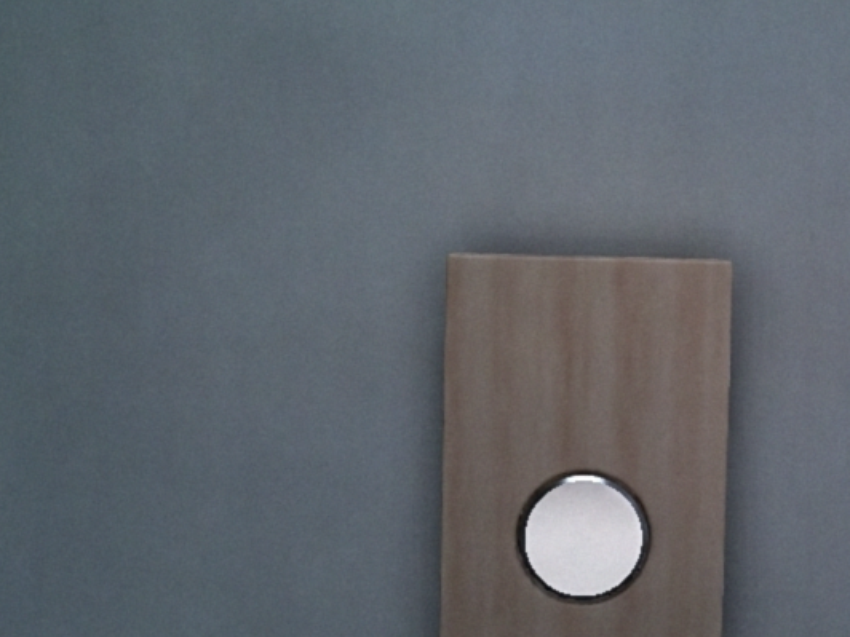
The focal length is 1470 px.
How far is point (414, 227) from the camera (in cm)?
9.6
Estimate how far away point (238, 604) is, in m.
0.097
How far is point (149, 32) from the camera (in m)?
0.095
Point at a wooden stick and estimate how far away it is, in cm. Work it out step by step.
Position in the image: (534, 546)
Edge pixels: (441, 521), (725, 527)
Apparent size = √((725 - 441)² + (527 - 521)²) = 284 px
Physical size ≈ 1.7 cm
Distance from the camera = focal length × physical size / apparent size = 1470 × 1.7 / 284 = 8.8 cm
